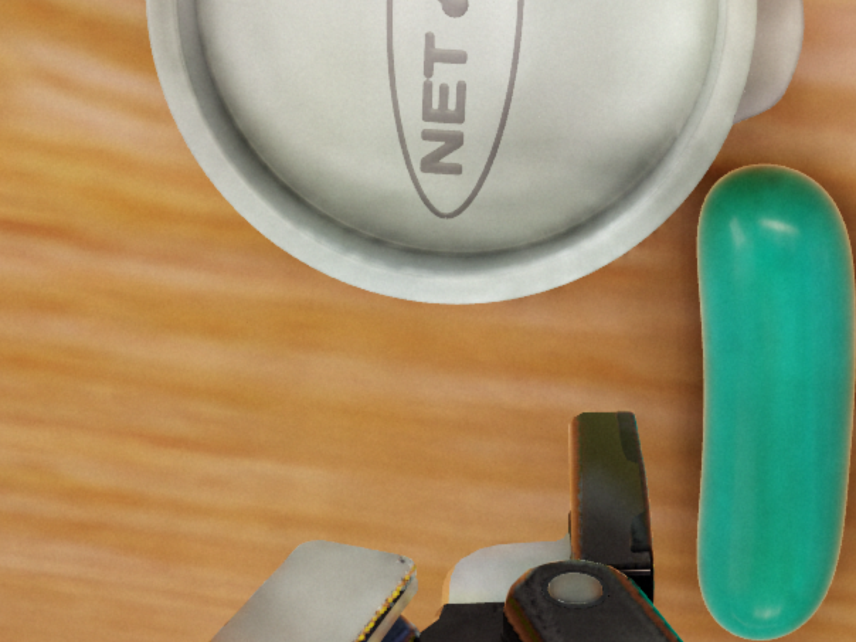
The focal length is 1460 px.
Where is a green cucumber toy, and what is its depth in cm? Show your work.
Location: (758, 503)
Edges: (776, 164), (776, 639)
Apparent size = 639 - 164 = 475 px
True size ≈ 7.0 cm
Depth = focal length · true size / apparent size = 1460 · 7.0 / 475 = 21.5 cm
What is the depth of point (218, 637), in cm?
10.6
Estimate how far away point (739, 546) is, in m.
0.21
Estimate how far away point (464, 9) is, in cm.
16.4
